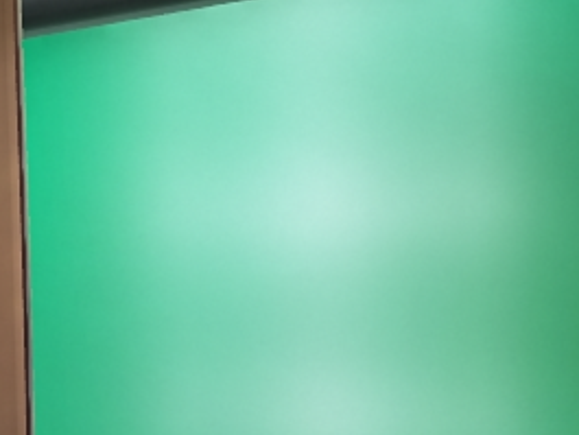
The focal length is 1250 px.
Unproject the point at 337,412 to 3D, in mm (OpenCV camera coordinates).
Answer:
(21, 86, 564)

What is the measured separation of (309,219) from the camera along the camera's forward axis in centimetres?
56.0

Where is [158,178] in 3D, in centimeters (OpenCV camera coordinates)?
(-5.6, -1.7, 53.4)

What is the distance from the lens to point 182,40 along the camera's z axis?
0.539 metres

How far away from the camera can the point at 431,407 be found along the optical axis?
0.582 m

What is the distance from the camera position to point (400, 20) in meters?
0.579

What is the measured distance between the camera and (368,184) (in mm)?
571

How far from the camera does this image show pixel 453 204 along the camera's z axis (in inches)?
23.14

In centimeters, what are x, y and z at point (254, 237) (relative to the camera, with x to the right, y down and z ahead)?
(-1.6, 0.9, 55.0)

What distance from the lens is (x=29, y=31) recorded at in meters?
0.428

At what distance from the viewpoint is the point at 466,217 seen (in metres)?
0.590

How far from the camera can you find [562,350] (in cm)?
60.8
